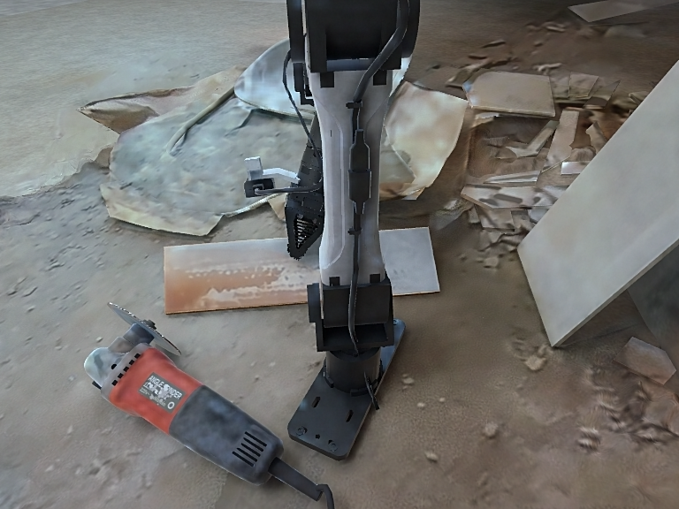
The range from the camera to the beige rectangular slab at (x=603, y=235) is 52.8 cm.
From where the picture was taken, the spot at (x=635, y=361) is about 52.0 cm away.
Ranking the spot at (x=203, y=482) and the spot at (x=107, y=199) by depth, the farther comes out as the spot at (x=107, y=199).
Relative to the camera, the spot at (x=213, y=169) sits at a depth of 90.9 cm.
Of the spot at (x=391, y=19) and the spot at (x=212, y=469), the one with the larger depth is the spot at (x=212, y=469).
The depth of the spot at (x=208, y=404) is 42.2 cm.
